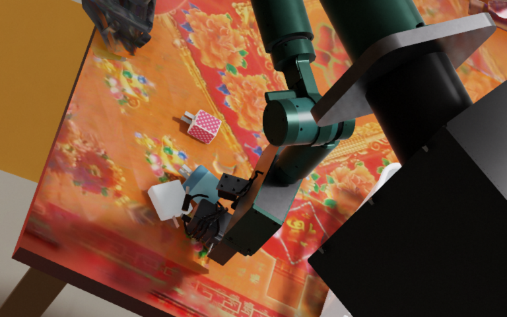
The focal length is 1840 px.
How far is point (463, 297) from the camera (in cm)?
175.0
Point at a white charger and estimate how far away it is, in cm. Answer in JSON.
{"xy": [168, 207], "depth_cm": 236.4}
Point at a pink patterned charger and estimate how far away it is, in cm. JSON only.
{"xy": [206, 133], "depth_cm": 244.4}
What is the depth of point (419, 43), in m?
1.73
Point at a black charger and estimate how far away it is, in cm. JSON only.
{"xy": [214, 217], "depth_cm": 236.5}
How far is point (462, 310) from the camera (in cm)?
175.8
